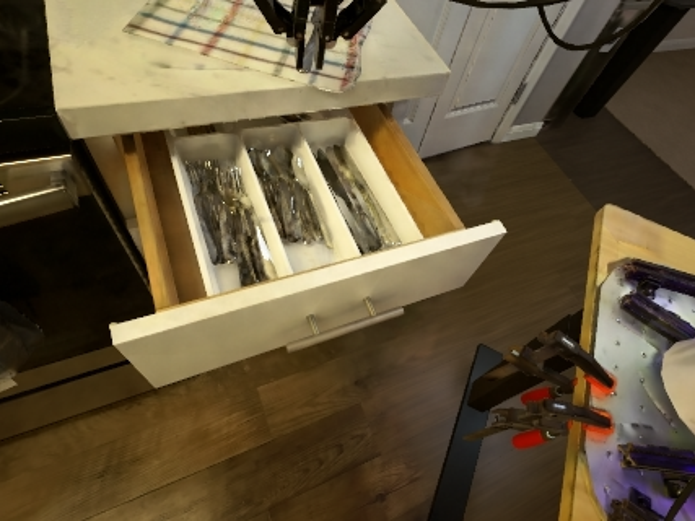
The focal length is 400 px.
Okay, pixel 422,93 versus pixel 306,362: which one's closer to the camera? Pixel 422,93
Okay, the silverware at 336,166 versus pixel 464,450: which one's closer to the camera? The silverware at 336,166
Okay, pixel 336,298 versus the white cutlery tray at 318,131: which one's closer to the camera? Pixel 336,298
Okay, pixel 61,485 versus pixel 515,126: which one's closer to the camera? Pixel 61,485
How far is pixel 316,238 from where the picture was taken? 581mm
